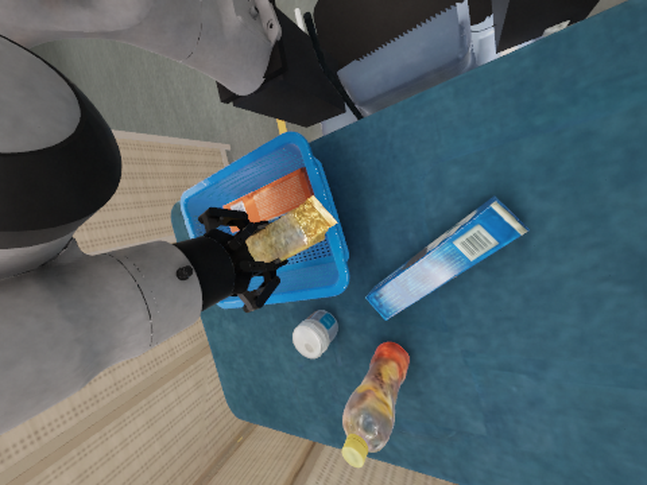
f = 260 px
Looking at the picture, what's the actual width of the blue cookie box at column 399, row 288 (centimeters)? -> 6.1
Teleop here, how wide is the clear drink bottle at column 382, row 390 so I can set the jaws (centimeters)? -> 6.4
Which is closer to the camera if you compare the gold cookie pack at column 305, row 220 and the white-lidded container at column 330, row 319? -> gold cookie pack
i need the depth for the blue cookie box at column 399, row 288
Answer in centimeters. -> 41.9
